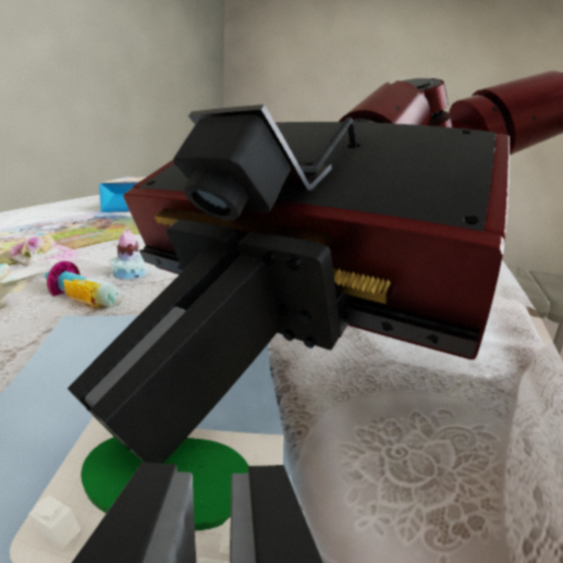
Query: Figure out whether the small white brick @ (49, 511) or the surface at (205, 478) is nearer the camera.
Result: small white brick @ (49, 511)
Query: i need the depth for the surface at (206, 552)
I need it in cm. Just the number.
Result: 7
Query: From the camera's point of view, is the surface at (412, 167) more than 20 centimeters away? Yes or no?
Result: no
